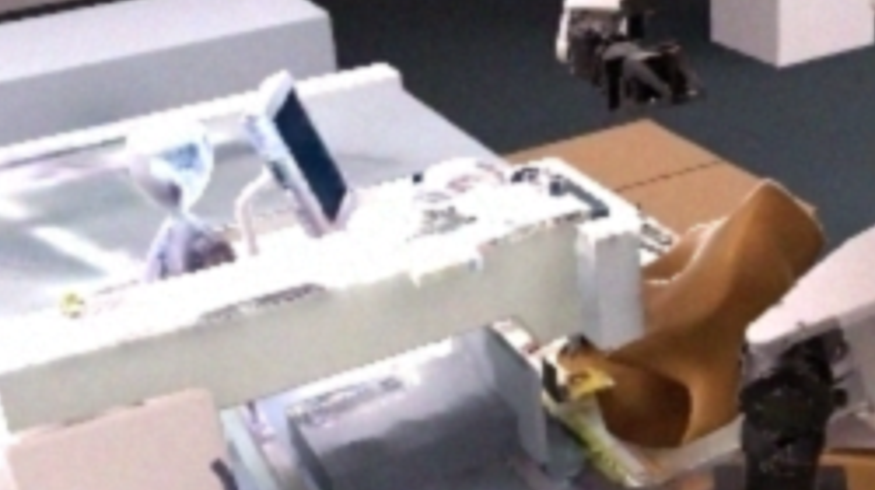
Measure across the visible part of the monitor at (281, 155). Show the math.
Actual size: about 18.4 cm
Opposite edges: (262, 86), (301, 226)
Size in pixels = sqrt((301 - 262)^2 + (226 - 86)^2) = 145 px
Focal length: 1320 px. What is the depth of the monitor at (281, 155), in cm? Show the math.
Distance from the camera = focal length * actual size / size in pixels = 1320 * 18.4 / 145 = 167.5 cm
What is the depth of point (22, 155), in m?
2.596
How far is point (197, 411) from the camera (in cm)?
117.5
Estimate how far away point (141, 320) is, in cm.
116.3
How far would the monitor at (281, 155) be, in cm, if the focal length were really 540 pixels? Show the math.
Distance from the camera = focal length * actual size / size in pixels = 540 * 18.4 / 145 = 68.5 cm
